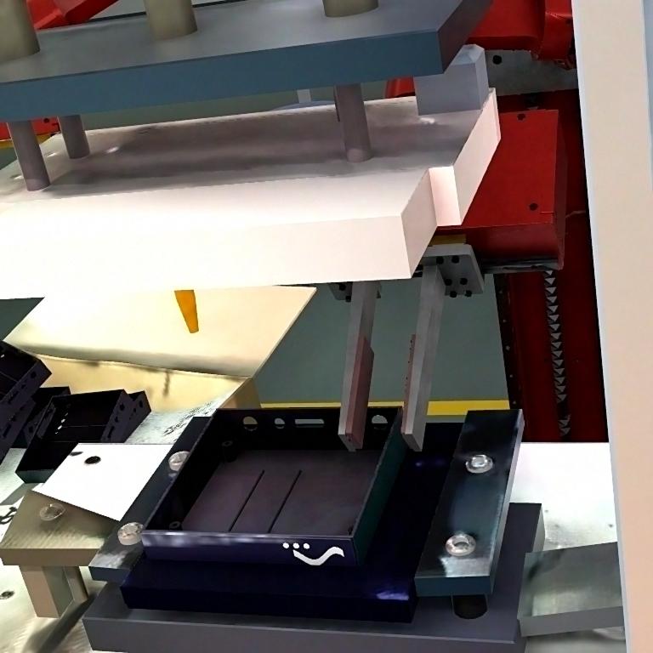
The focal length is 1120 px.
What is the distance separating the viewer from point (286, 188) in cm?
40.3

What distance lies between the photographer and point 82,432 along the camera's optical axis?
127.2 cm

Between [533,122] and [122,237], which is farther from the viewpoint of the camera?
[533,122]

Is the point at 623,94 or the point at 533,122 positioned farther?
the point at 533,122

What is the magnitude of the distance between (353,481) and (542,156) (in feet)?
0.632

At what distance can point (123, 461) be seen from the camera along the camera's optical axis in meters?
0.737

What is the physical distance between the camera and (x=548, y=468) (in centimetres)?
64.1

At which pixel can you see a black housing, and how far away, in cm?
(94, 421), 127.7 cm

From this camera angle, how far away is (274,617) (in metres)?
0.534

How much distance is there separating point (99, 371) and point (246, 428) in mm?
825

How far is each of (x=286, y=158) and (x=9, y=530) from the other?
0.270m

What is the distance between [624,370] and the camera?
1.012 feet

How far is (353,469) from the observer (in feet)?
1.935

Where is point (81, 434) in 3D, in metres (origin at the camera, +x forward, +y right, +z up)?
(1.270, -0.279, -0.123)

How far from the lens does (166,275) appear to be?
1.288ft

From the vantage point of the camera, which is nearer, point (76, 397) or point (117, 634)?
point (117, 634)

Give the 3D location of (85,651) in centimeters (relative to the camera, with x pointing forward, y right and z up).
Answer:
(56.9, -12.3, -16.6)

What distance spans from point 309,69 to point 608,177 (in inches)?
4.92
